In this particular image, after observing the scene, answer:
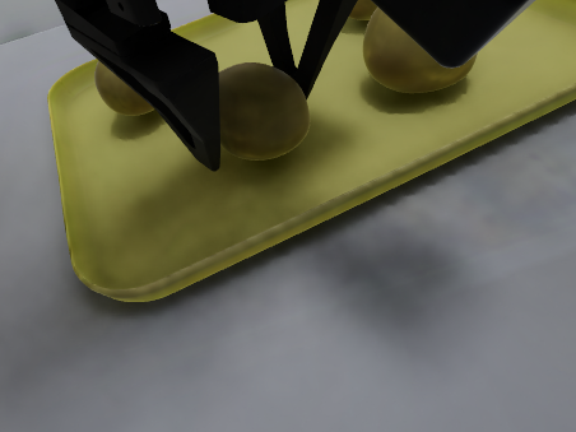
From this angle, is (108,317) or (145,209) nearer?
(108,317)

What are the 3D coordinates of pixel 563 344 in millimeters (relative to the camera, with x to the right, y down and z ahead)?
(86, 41, 143)

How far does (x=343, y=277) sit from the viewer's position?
0.169 m

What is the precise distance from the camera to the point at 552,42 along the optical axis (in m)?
0.246

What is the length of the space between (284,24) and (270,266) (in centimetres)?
11.7

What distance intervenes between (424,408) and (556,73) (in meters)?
0.187

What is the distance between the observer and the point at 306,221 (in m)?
0.173

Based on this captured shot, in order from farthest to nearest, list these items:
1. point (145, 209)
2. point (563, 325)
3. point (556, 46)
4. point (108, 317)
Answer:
point (556, 46) → point (145, 209) → point (108, 317) → point (563, 325)

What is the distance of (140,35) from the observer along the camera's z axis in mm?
128

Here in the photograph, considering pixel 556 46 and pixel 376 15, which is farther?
pixel 556 46

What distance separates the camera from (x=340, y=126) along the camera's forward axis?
22.6 centimetres

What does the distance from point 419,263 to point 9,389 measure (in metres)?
0.166

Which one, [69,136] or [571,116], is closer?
[571,116]

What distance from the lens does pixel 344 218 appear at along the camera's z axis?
0.618ft

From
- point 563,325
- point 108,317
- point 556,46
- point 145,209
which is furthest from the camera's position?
point 556,46

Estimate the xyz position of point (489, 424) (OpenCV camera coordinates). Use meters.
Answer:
(0.058, 0.061, 0.131)

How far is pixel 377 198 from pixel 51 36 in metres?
0.363

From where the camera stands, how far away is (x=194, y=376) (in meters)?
0.150

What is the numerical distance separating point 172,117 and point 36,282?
0.100 m

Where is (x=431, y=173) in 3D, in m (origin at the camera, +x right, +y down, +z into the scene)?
(0.064, -0.019, 0.199)

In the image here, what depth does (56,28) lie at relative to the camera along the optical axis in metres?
0.391

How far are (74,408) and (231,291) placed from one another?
0.232ft

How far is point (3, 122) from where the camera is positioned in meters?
0.289
